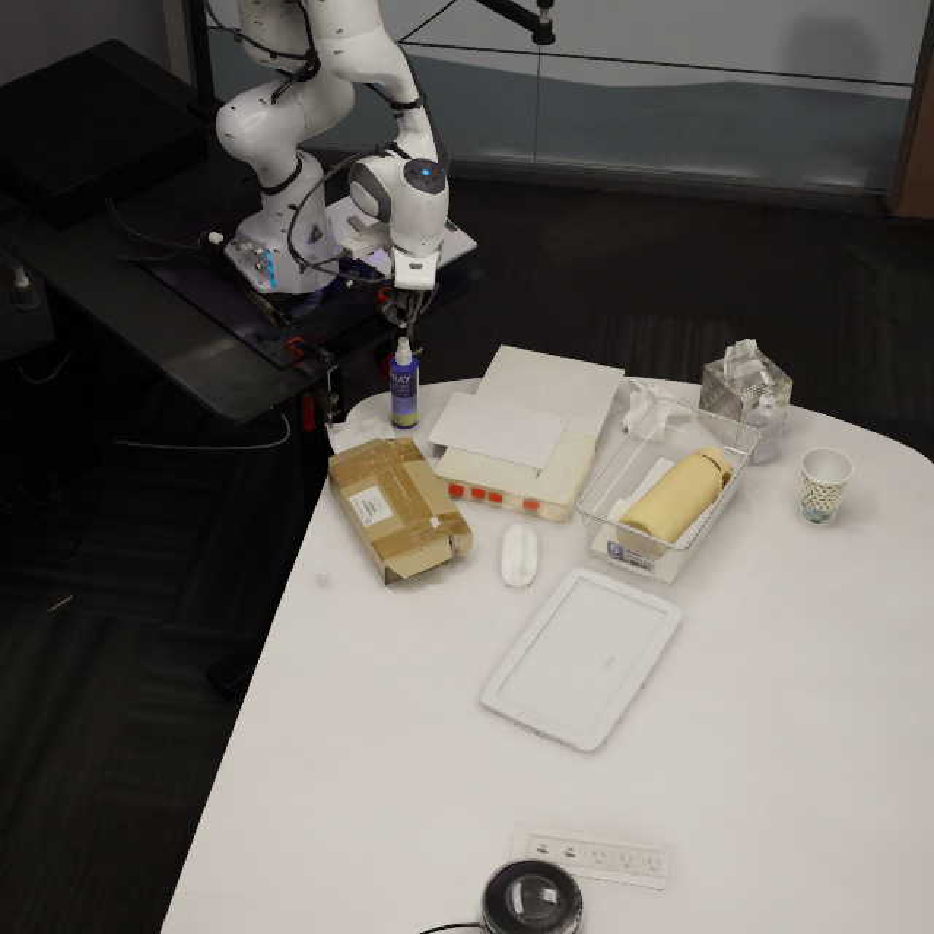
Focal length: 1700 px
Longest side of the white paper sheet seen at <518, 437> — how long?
0.21 metres or so.
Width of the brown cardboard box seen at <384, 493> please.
Close to 0.17 metres.
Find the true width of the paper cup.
Close to 0.07 metres.
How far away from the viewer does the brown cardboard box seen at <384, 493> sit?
Depth: 2.84 metres.
